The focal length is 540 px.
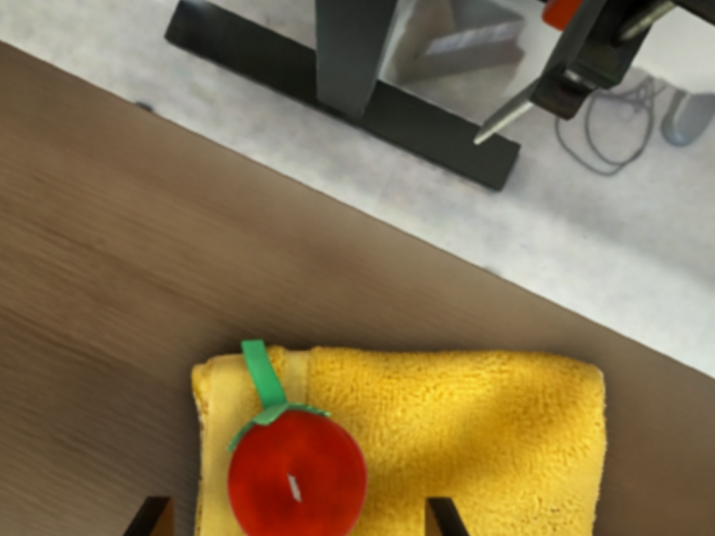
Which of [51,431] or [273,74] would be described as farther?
[273,74]

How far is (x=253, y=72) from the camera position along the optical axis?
84.4 centimetres

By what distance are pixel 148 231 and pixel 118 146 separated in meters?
0.04

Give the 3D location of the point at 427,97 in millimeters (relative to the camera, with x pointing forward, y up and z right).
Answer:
(944, 291, 117)

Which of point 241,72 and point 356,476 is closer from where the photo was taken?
point 356,476

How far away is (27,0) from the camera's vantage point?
2.921 feet

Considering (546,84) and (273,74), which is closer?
(546,84)

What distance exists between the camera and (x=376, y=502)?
222 millimetres

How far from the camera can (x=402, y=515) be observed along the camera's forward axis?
0.22m

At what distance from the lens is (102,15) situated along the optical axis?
900mm

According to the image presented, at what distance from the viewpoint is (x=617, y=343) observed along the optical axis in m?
0.25

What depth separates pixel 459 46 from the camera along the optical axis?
94.3 centimetres

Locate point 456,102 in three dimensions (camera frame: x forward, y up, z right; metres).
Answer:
(0.947, 0.282, 0.167)

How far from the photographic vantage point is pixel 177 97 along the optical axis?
3.004 feet

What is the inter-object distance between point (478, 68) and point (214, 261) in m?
0.83

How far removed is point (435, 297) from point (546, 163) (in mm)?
796

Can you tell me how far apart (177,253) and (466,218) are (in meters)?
0.77
